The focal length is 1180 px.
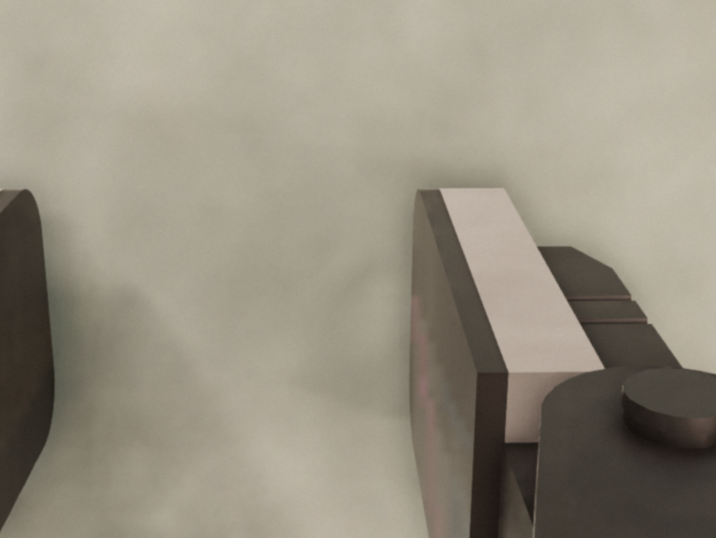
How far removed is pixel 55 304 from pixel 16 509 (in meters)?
0.018

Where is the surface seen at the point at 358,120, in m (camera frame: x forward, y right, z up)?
(0.101, 0.000, 0.013)

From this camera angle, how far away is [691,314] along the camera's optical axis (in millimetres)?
102

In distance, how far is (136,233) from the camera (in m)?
0.101

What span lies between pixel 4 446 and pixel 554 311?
4.3 centimetres

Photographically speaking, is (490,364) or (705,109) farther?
(705,109)

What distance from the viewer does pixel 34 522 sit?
0.102 metres

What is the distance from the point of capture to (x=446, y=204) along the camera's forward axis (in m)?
0.087

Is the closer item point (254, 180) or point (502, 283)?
point (502, 283)

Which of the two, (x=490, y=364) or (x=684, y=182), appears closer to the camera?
(x=490, y=364)

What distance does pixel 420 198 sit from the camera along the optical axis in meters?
0.090

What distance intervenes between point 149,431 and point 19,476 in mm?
14

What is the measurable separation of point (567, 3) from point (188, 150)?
0.035 metres

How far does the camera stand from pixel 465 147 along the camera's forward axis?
101mm

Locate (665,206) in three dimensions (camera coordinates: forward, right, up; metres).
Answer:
(0.102, 0.026, 0.005)

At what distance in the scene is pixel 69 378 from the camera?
0.333ft

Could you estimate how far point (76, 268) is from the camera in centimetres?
10.1

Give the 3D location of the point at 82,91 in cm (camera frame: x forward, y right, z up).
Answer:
(10.1, -2.4, 1.5)

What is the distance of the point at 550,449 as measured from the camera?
0.165 ft

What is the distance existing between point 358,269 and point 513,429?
0.139 feet
